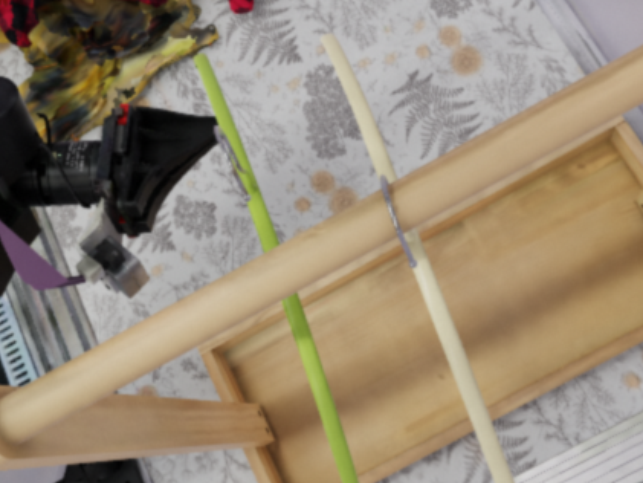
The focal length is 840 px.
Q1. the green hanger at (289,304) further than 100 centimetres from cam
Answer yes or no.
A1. no

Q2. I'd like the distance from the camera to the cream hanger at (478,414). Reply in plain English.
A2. The cream hanger at (478,414) sits 52.0 centimetres from the camera.

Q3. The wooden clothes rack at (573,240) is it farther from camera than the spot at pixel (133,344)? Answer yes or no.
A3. yes

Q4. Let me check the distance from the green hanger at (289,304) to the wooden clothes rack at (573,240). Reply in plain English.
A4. The wooden clothes rack at (573,240) lies at a distance from the green hanger at (289,304) of about 52.5 centimetres.

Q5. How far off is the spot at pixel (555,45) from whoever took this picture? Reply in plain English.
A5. In this image, the depth of the spot at pixel (555,45) is roughly 105.1 centimetres.

